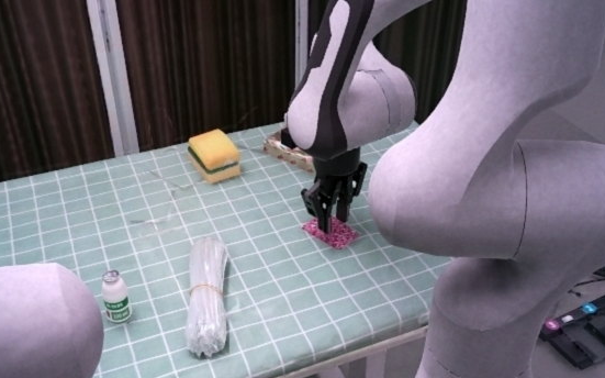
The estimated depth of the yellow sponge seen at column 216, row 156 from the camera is 1.229 metres.
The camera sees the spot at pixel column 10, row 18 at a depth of 1.219 metres.
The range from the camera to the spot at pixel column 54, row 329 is 0.438 metres.
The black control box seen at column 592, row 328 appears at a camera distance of 1.943 metres.
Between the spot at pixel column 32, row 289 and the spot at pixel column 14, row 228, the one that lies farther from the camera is the spot at pixel column 14, row 228.
